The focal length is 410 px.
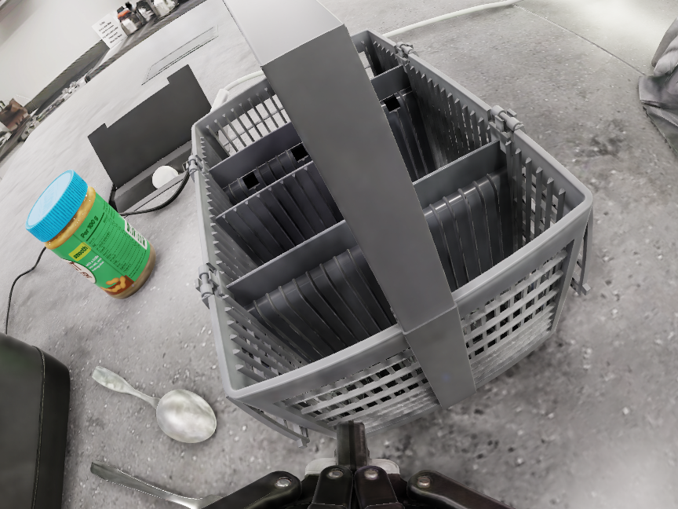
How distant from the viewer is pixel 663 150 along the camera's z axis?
0.251m

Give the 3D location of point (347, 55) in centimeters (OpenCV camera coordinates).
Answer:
(0.1, -3.6, 6.7)

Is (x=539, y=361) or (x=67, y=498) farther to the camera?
(x=67, y=498)

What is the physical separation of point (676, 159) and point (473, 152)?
0.226m

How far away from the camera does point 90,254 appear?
328 mm

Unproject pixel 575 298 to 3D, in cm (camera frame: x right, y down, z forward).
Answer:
(14.6, 2.6, 22.1)

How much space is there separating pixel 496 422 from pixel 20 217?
993 millimetres

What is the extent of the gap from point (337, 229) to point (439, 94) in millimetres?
100

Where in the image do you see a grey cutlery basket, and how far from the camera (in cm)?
(336, 242), 17.8 cm

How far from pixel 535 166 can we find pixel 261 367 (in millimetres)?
140

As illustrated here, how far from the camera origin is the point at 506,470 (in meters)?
0.182

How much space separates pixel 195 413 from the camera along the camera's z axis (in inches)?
10.26

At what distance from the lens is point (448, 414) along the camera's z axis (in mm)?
213

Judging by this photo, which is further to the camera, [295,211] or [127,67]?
[127,67]

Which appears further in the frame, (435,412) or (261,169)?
(261,169)

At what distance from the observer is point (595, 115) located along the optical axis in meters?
0.298

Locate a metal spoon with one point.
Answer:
[192,411]

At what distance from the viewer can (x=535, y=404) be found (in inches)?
7.75

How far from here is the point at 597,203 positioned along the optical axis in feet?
0.824

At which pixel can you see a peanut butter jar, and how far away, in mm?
(122, 269), 358 mm
